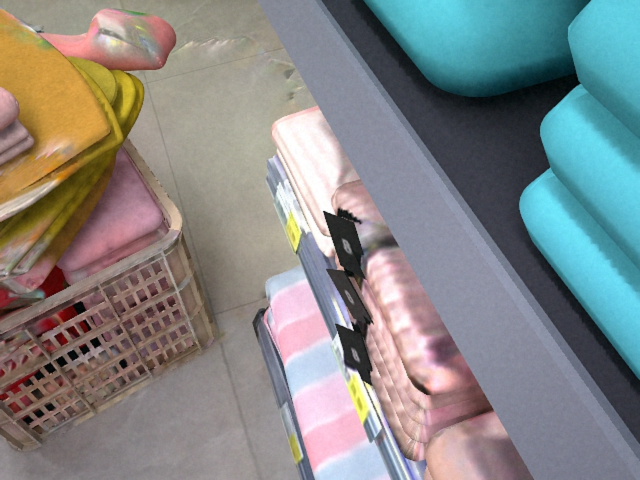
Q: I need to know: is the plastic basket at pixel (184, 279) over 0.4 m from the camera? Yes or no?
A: yes
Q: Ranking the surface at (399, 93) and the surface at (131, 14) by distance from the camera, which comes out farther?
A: the surface at (131, 14)
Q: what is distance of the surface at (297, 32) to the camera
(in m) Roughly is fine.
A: Depth: 0.35 m.
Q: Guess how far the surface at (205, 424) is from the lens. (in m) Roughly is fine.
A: I'd say 1.02 m.
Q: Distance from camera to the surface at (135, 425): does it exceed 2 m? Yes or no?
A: no
